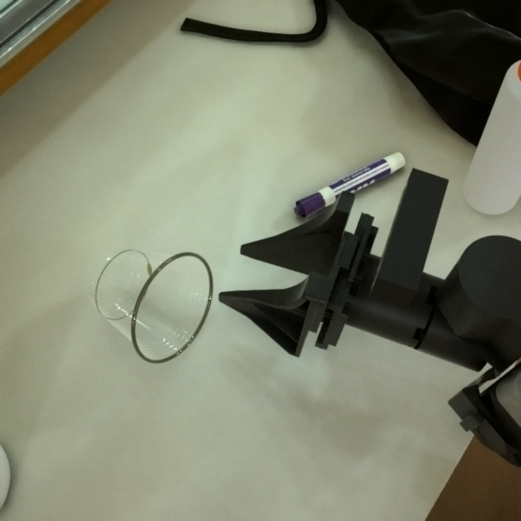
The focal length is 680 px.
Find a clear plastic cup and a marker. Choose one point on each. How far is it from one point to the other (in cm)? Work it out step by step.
Clear plastic cup: pixel (142, 311), depth ≈ 60.3 cm
Marker: pixel (393, 160), depth ≈ 65.8 cm
Offset across the image ≈ 27.4 cm
Depth offset = 65.8 − 60.3 = 5.5 cm
Total distance = √(offset across the image² + depth offset²) = √(27.4² + 5.5²) = 27.9 cm
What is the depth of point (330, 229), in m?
0.511
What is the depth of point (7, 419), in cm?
56.0
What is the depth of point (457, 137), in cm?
69.0
